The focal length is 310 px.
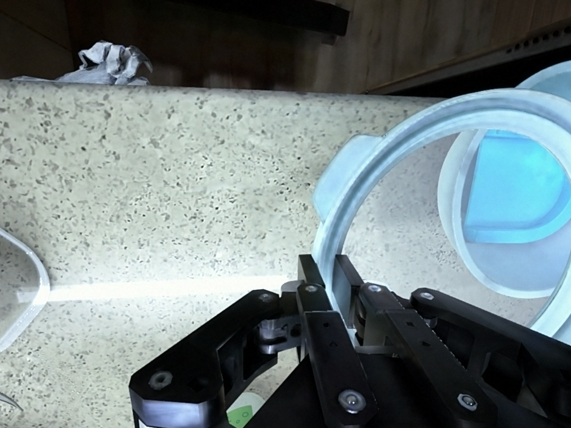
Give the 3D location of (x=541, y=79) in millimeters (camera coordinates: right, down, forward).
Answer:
(176, -93, 220)

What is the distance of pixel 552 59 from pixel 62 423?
68.4 centimetres

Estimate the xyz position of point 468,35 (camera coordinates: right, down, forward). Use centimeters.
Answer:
(66.7, -65.2, 116.4)

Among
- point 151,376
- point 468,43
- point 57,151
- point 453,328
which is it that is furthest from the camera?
point 468,43

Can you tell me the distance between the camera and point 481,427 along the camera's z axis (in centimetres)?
6.2

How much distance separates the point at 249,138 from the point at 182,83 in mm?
893

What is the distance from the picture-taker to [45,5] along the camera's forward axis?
73.8 cm

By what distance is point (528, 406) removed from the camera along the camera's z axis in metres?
0.086

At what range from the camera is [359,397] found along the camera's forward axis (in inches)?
2.58

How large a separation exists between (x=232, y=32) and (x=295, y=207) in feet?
3.119

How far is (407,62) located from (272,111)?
108.8 centimetres

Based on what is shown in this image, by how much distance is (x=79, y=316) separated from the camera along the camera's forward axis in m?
0.281

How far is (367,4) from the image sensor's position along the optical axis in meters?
1.075

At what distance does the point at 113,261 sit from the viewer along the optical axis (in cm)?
27.6

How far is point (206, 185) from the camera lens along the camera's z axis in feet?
0.903

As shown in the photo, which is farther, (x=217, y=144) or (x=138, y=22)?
(x=138, y=22)

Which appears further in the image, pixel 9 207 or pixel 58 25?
pixel 58 25
